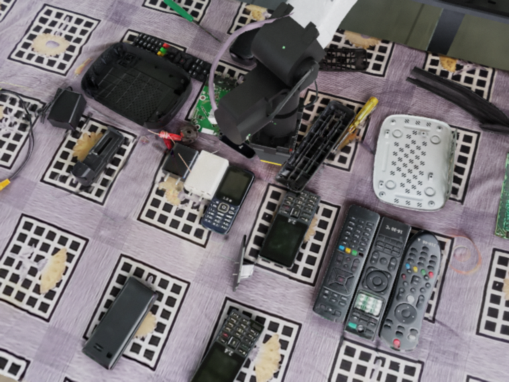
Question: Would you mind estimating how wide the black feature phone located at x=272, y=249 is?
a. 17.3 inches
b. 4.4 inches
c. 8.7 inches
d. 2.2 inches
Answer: d.

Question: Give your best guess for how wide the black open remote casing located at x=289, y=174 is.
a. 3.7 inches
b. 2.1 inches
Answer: b.

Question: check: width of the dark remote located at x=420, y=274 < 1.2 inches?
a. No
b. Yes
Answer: a.

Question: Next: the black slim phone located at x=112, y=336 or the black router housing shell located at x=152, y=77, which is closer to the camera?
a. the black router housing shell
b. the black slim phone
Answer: b.

